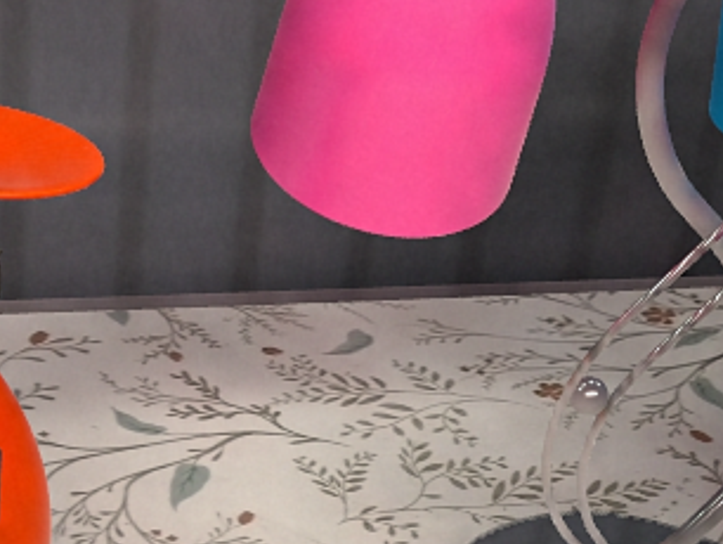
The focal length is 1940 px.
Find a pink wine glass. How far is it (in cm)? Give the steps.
Location: (383, 22)
Edge pixels: (279, 26), (535, 102)
Span in the image = √((535 - 279)² + (102 - 26)²) = 267 px
Real span ≈ 7.7 cm
Depth = focal length · real span / span in the image = 1940 · 7.7 / 267 = 55.9 cm
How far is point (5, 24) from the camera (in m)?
0.853
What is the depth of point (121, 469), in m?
0.787
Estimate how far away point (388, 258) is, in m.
0.953
